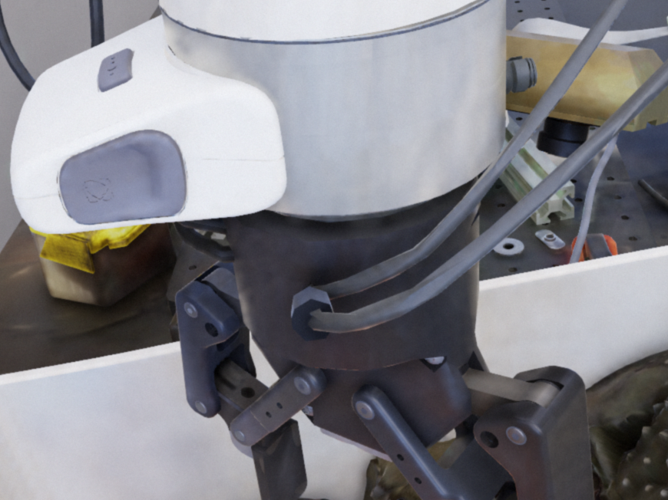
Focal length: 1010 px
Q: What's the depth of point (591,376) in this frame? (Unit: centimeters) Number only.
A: 52.6
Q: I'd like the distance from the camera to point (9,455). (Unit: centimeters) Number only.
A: 49.3
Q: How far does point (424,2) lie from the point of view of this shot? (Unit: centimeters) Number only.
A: 22.3
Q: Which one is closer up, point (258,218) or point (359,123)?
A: point (359,123)
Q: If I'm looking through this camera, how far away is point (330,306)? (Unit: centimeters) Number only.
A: 24.2
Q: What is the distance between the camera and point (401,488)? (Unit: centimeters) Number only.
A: 52.0
